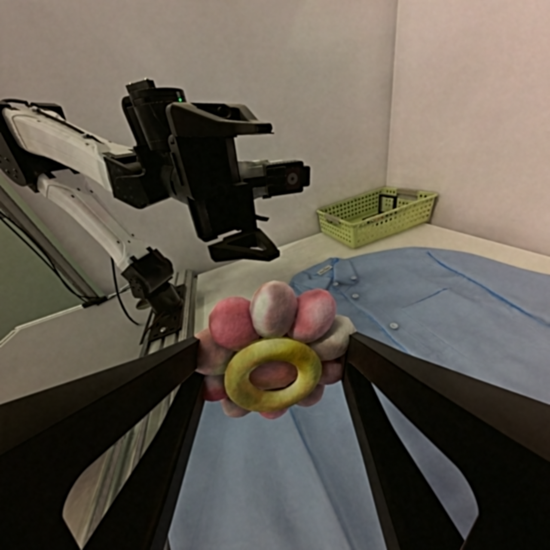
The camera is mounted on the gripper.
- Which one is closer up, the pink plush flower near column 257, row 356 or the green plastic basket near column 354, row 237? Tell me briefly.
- That would be the pink plush flower.
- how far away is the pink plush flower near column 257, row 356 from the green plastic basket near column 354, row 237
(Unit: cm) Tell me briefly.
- It's about 56.3 cm.
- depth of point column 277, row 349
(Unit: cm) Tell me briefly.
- The depth is 6.5 cm.
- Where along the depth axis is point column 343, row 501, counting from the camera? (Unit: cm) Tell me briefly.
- Approximately 19.2 cm.
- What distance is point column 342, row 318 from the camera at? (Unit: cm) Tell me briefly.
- Estimated at 8.0 cm.
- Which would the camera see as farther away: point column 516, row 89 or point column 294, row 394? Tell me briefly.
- I'd go with point column 516, row 89.
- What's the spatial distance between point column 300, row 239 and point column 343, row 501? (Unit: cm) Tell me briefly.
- Close to 63.0 cm.
